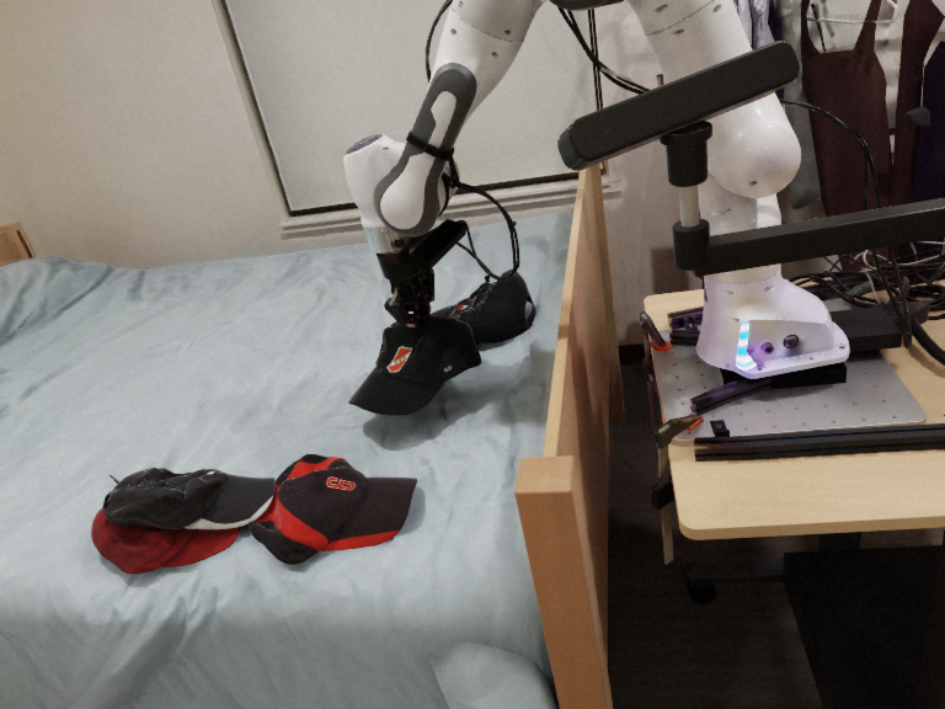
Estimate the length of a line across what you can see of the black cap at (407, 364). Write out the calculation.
Physical size ~ 24.5 cm
Edge pixels: (354, 404), (464, 322)
Size in pixels = sqrt((464 - 354)**2 + (404 - 322)**2) = 137 px
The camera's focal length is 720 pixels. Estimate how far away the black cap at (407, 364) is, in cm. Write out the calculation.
Distance = focal length * physical size / size in pixels = 720 * 24.5 / 137 = 128.8 cm
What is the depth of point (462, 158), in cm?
262.7
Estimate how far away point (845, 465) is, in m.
0.963
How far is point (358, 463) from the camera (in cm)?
123.5
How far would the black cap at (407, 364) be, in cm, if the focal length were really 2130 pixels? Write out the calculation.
Distance = focal length * physical size / size in pixels = 2130 * 24.5 / 137 = 380.9 cm
